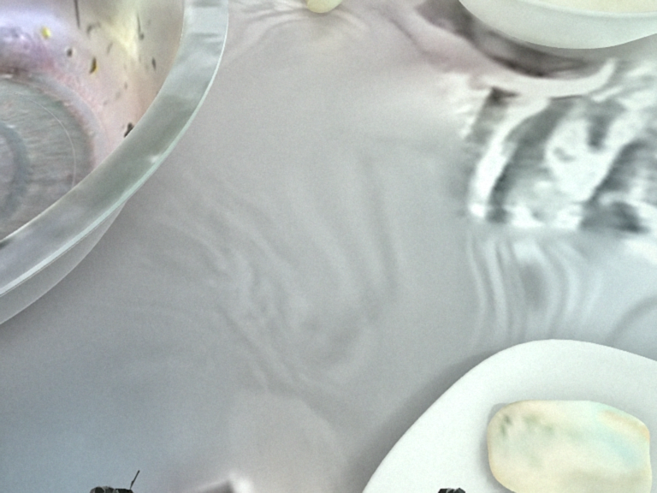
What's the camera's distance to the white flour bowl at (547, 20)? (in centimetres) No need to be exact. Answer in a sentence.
The white flour bowl at (547, 20) appears at a camera distance of 31 centimetres.
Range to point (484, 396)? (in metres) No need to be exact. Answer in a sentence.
Point (484, 396) appears at a camera distance of 0.22 metres.
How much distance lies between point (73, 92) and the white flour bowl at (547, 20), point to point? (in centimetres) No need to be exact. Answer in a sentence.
A string stretched from point (73, 92) to the white flour bowl at (547, 20) would measure 23 centimetres.
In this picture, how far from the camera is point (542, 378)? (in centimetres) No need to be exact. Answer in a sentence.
Seen from the camera, point (542, 378) lies at a depth of 22 centimetres.
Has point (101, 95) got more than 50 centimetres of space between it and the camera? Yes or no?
no
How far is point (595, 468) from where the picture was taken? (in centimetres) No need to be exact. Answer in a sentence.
Relative to the camera, point (595, 468) sits at a depth of 18 centimetres.
